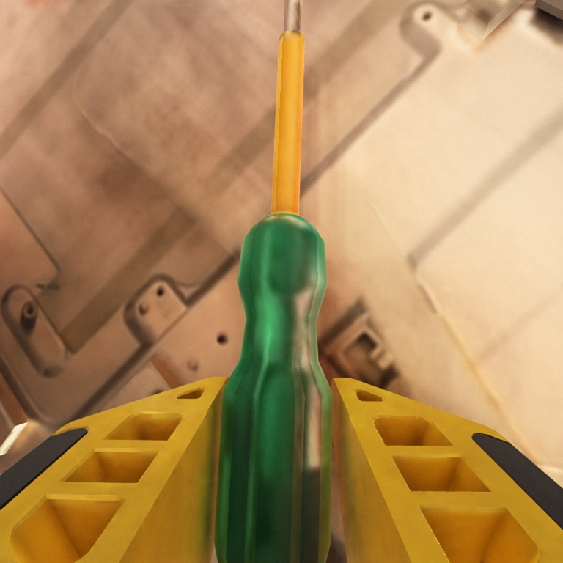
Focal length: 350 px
What is the true 3D distance from the green-handled screwdriver at <277, 286> to the point at <443, 441>?

about 0.043 m

What is the true 3D distance from the point at <254, 414> to the point at <286, 373>?

about 0.011 m

What is the true 3D distance from the point at <360, 490> to the point at <562, 516>?

about 0.028 m

What is the true 3D distance from the point at <345, 381> to the point at <427, 414>?

about 0.021 m

So how far away from us is the point at <254, 414> in this picture?

about 0.072 m

For this image, determine the depth of the green-handled screwdriver at <277, 286>.

about 0.077 m

